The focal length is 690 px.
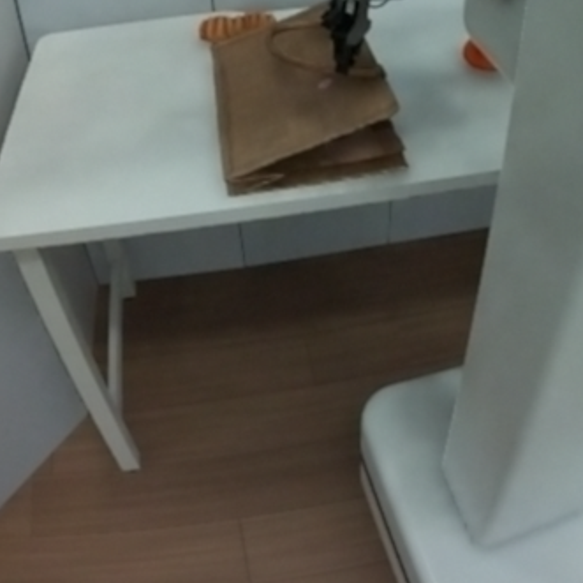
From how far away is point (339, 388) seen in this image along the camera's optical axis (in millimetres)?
1593

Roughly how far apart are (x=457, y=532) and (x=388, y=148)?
0.602 m

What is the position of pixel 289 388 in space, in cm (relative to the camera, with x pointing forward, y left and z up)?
(160.1, 0.6, -22.5)

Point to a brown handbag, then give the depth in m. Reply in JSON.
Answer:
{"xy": [256, 67], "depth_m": 1.077}

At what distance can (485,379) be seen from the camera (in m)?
0.810

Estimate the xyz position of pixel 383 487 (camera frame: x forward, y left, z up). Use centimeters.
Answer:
(111.9, -14.3, -32.7)

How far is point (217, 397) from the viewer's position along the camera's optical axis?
159.5cm

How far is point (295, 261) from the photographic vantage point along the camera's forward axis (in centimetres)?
186.7

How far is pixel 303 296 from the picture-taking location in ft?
5.851

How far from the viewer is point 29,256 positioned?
0.967 meters

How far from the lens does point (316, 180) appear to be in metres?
0.940

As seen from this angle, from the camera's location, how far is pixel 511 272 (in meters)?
0.665
